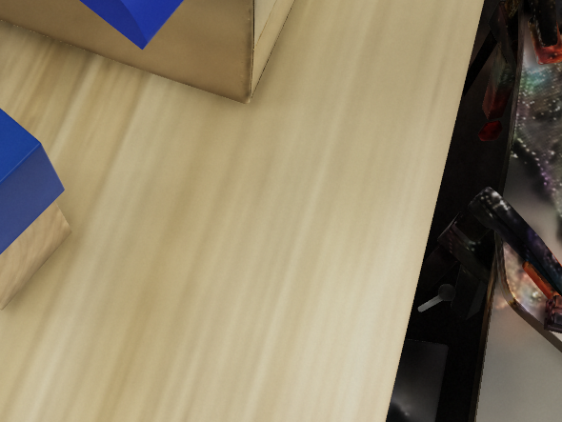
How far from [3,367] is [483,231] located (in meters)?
0.43

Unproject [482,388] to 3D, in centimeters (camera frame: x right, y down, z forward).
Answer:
(15.1, 13.3, 62.2)

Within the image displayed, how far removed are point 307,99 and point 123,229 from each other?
12.0 centimetres

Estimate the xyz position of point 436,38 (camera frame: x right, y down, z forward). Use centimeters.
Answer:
(8.7, -9.7, 44.4)

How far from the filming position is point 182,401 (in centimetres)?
37.0

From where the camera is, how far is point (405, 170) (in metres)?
0.42

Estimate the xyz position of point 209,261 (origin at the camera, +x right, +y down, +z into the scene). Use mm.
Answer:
(-36, 25, 393)

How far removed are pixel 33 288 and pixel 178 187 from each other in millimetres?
87

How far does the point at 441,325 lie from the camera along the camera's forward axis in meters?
1.45

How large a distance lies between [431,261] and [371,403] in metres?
0.43

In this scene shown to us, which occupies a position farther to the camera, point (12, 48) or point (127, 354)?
point (12, 48)

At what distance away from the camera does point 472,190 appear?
1536 mm

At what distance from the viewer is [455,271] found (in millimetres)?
1480

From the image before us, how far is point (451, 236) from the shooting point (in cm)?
70.9

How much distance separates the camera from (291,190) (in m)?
0.41

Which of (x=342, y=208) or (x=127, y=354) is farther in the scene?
(x=342, y=208)

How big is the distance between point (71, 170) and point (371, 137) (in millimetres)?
158

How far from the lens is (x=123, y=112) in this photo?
1.366ft

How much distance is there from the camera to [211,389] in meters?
0.37

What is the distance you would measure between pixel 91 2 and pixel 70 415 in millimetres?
193
